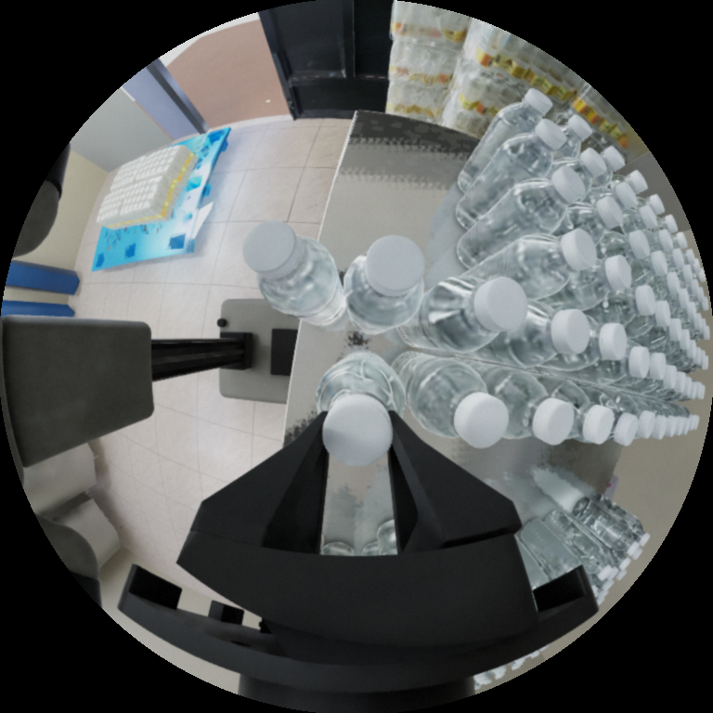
Prompt: depth from camera for the point at column 425, row 367
In inches, please. No need to be exact.
Response: About 7 inches.

Prompt: Using depth, how far is the point at column 441, row 411 from the filled bottle @ column 584, row 515 in inches? No need to be exact.
Response: About 23 inches.

Prompt: Out of the point at column 559, row 172 and the wrapped pack @ column 416, row 83, which is closer in?
Response: The point at column 559, row 172.

